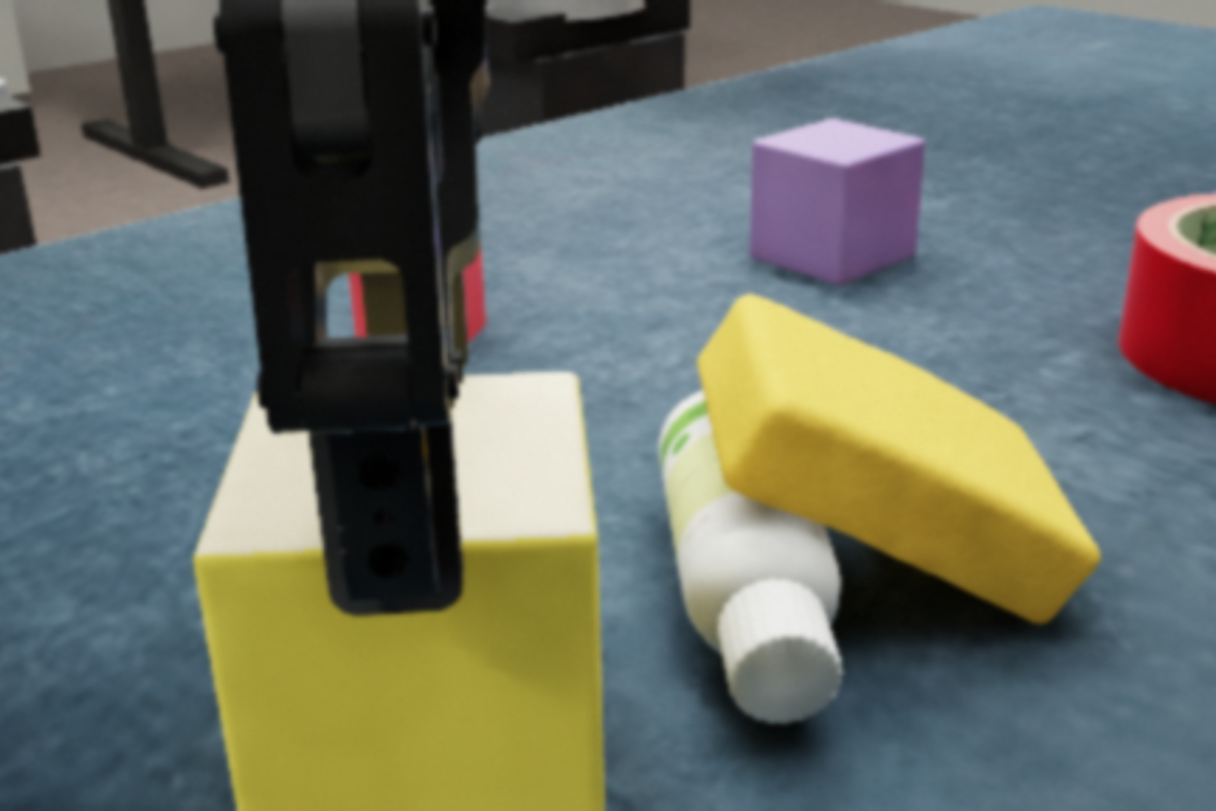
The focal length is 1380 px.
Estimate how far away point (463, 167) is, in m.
0.212
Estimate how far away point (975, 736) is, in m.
0.308
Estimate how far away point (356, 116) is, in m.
0.173
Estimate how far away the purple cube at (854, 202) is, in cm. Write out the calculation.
True size ~ 7.0 cm
Edge pixels: (751, 194), (919, 208)
Apparent size = sqrt((919 - 751)**2 + (208 - 194)**2) = 169 px
Depth = focal length * true size / apparent size = 1380 * 7.0 / 169 = 57.2 cm
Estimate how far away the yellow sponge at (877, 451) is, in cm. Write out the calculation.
True size ~ 10.7 cm
Edge pixels: (698, 371), (1097, 550)
Apparent size = sqrt((1097 - 698)**2 + (550 - 371)**2) = 437 px
Depth = focal length * true size / apparent size = 1380 * 10.7 / 437 = 33.8 cm
